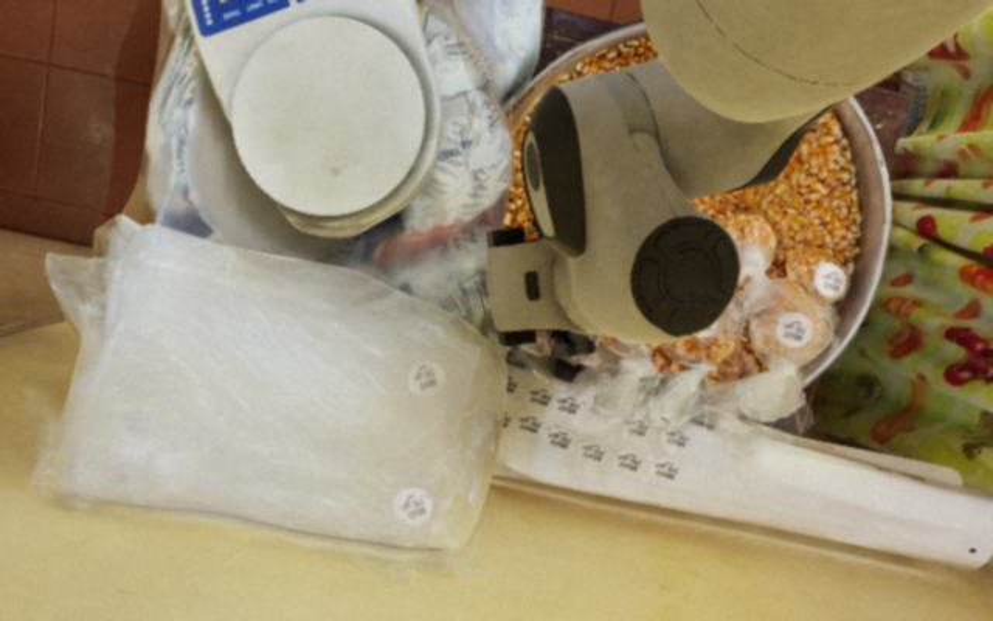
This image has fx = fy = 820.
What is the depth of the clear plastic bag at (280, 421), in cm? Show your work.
Actual span ≈ 26.7 cm
Edges: (90, 374), (449, 463)
Apparent span = √((449 − 90)² + (463 − 374)²) = 370 px
Distance from the camera = focal length × actual span / apparent span = 820 × 26.7 / 370 = 59.2 cm
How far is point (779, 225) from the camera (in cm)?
80.0
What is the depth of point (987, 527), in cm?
73.1
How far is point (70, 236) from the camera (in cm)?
166.2
